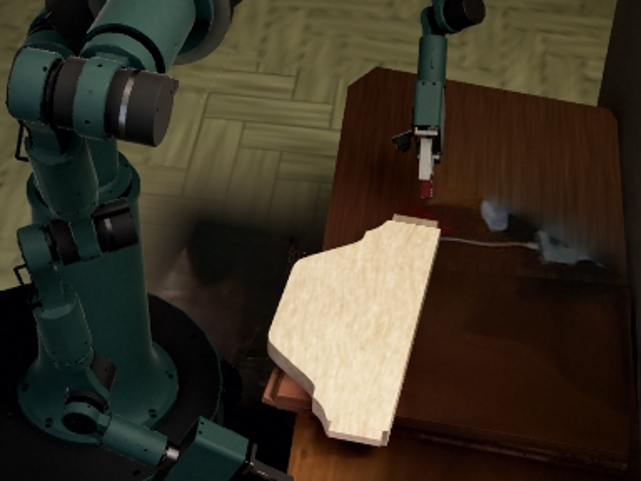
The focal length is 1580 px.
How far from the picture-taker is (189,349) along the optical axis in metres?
2.55

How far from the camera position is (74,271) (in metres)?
2.22

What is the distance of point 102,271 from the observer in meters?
2.22

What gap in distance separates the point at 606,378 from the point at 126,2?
103.4 cm

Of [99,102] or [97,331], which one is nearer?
[99,102]

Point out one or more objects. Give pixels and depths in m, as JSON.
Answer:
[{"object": "light wooden board", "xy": [364, 323], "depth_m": 2.367}]

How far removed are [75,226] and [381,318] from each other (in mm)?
667

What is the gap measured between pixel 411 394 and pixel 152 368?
416 millimetres

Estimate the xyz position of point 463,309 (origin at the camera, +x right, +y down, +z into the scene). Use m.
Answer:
(0.221, 0.107, 2.450)

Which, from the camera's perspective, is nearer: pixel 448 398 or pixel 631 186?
pixel 448 398

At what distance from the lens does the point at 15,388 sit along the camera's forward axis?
2.46 m

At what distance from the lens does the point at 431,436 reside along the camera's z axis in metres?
2.27

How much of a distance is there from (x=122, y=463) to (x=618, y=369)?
2.470 feet

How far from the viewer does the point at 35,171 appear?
1717 mm

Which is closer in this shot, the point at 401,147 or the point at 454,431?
the point at 454,431

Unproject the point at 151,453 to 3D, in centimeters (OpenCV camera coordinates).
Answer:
(-22.3, 28.0, 207.8)

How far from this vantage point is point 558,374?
2343 mm

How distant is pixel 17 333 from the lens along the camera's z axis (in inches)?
98.76
